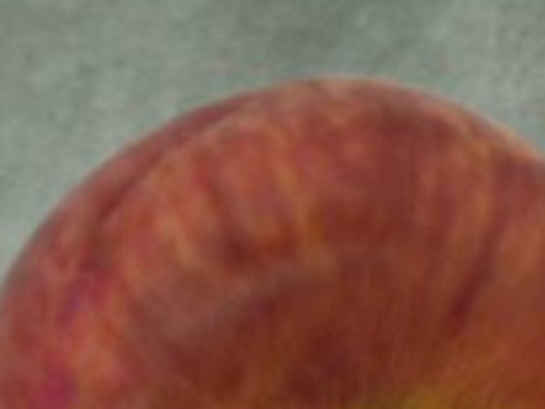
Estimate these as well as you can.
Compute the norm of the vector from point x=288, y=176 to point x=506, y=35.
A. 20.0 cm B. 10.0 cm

A. 20.0 cm

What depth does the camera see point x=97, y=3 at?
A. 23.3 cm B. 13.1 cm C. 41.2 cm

A. 23.3 cm

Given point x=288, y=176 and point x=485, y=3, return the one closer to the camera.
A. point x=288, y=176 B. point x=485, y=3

A. point x=288, y=176

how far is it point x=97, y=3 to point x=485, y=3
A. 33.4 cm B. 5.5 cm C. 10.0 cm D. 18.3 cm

C. 10.0 cm

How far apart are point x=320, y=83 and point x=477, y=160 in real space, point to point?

1.5 cm

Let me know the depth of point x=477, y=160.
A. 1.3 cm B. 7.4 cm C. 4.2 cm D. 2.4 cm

B. 7.4 cm

